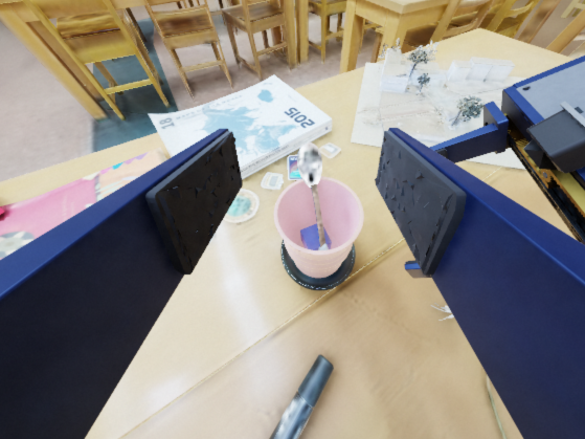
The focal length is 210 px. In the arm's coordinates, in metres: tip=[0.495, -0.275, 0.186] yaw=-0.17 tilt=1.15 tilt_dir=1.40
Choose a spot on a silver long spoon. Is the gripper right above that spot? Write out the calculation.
Silver long spoon: at (312, 176)
Spot straight below the gripper: (310, 267)
Offset right in the image ≈ 0.003 m
Offset up in the image ≈ 0.067 m
Image right, in the arm's axes = (cos(yaw), sin(yaw)) = (cos(-0.17), sin(-0.17)) = (0.986, -0.169)
Image up, in the arm's axes = (-sin(yaw), cos(yaw)) = (0.169, 0.986)
Move = offset right × image right + offset up × image up = 0.003 × (0.986, -0.169) + 0.067 × (0.169, 0.986) = (0.014, 0.066) m
Target = tip + move = (0.495, -0.275) + (0.014, 0.066) = (0.509, -0.209) m
Distance to move = √(0.014² + 0.066²) = 0.067 m
Lined up (within 0.02 m)? 0.067 ≥ 0.02, so no
